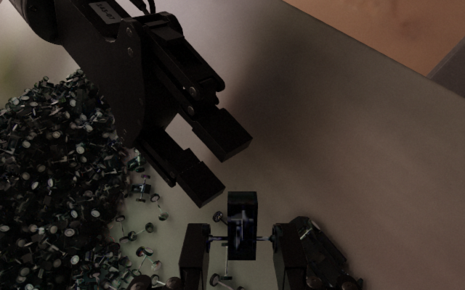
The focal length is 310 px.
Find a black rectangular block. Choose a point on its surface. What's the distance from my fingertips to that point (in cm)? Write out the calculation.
Where the fingertips would meet: at (241, 246), depth ≈ 11.8 cm
Black rectangular block: at (245, 200), depth ≈ 10.3 cm
Ahead = object depth − fingertip depth = 10.3 − 11.8 = -1.5 cm
Right of the fingertips ≈ 0.1 cm
Down from the fingertips ≈ -2.0 cm
Distance = √(ahead² + right² + down²) = √((-1.5)² + 0.1² + (-2.0)²) = 2.5 cm
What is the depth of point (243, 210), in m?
0.10
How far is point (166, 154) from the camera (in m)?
0.19
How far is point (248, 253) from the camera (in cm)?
11.1
